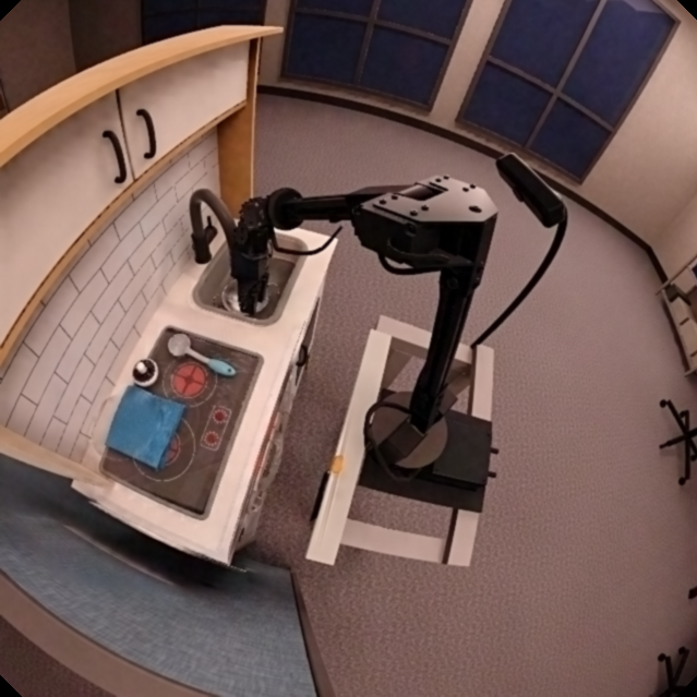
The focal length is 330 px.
Q1. What's the depth of the point at (280,225) in this frame?
(A) 28.9 inches
(B) 13.5 inches
(C) 132.9 inches
(D) 62.0 inches
A1. (B)

Q2. How much larger is the depth of the point at (400,565) than that of the blue folded cloth at pixel (151,420)?
(A) 7.3 inches
(B) 20.2 inches
(C) 33.4 inches
(D) 12.2 inches
A2. (B)

Q3. From the camera, how far is the tap spout at pixel (201,194)?
(A) 33.5 inches
(B) 17.3 inches
(C) 64.9 inches
A3. (B)

Q4. Measure the straight-line distance from the tap spout at pixel (201,194) to the blue folded cloth at pixel (151,420).
(A) 9.0 inches
(B) 14.0 inches
(C) 5.8 inches
A4. (B)

Q5. From where this photo was taken, how far away is the grey spoon at pixel (181,346)?
(A) 11.7 inches
(B) 34.1 inches
(C) 20.0 inches
A5. (C)

Q6. How far does the point at (247,184) lie from the point of view of this shot?
(A) 16.1 inches
(B) 23.8 inches
(C) 11.0 inches
A6. (B)

